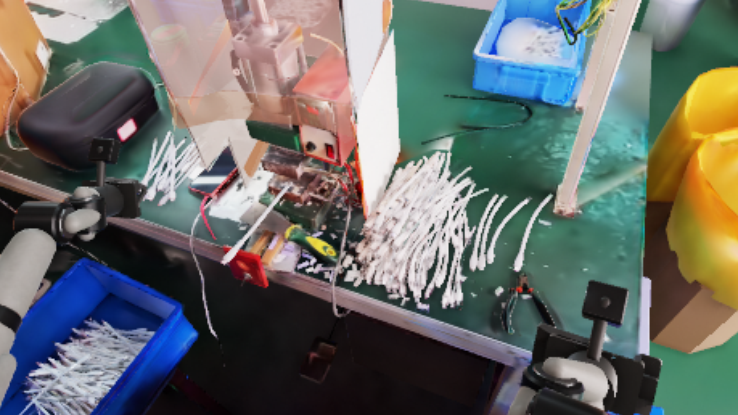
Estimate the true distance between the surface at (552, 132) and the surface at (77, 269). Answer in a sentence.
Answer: I'd say 1.110 m.
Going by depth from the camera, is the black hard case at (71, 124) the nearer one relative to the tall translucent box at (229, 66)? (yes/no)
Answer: no
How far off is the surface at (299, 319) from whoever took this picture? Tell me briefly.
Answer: Looks like 1.615 m.
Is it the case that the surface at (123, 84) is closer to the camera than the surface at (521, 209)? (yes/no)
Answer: no
